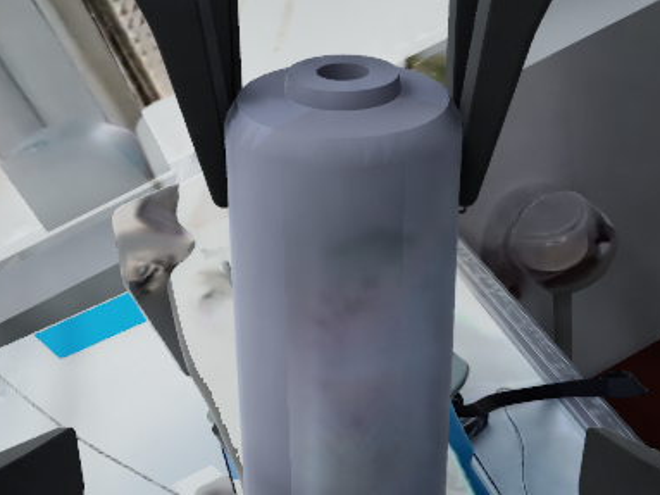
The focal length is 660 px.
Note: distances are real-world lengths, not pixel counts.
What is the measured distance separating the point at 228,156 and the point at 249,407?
55mm

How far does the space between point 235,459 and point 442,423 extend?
191mm

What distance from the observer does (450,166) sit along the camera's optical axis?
0.353 ft

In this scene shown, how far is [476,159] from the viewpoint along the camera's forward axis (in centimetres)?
11.3

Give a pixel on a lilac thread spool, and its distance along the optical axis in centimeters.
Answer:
[314,194], 10.0 centimeters

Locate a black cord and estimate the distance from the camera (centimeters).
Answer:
(602, 387), 49.3 centimeters

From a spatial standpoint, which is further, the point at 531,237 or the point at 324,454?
the point at 531,237

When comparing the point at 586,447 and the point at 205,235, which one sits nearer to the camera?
the point at 586,447

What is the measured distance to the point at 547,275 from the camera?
888mm

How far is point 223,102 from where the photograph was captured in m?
0.112

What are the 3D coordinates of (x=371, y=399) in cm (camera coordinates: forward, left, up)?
(12.2, -0.8, -2.8)

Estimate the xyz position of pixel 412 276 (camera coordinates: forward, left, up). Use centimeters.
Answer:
(11.1, -1.4, -0.5)

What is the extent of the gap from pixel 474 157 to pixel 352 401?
1.93 inches

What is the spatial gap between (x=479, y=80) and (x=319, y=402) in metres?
0.064

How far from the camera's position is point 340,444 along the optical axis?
12.7 cm

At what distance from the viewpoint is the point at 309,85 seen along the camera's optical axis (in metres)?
0.105

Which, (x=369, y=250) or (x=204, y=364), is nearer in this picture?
(x=369, y=250)

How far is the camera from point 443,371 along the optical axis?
0.433ft

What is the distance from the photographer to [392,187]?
0.330 feet
